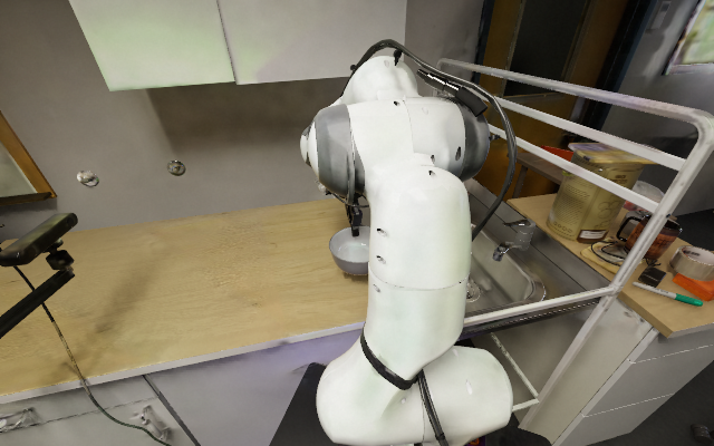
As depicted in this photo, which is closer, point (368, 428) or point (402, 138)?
point (402, 138)

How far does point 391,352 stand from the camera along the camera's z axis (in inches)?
12.61

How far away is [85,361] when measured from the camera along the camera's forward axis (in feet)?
2.215

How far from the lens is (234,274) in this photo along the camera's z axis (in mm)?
901

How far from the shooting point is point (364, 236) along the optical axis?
0.926 m

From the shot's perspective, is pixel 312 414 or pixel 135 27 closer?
pixel 312 414

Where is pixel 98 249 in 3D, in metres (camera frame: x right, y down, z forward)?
(-0.883, 0.090, 1.020)

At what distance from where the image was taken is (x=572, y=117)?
1.937m

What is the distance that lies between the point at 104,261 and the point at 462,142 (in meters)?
1.150

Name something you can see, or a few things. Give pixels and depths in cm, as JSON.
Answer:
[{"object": "orange plastic case", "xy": [698, 288], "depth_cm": 78.7}]

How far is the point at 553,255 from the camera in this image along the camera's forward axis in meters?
0.918

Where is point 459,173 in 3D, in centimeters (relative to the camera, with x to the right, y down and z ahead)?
(12.0, -5.8, 35.2)

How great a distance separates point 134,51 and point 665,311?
5.379 feet

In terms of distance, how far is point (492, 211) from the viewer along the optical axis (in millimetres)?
346

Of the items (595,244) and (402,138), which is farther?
(595,244)

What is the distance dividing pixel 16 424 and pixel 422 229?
39.43 inches

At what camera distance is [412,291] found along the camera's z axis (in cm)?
28.6

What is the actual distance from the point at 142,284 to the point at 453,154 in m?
0.949
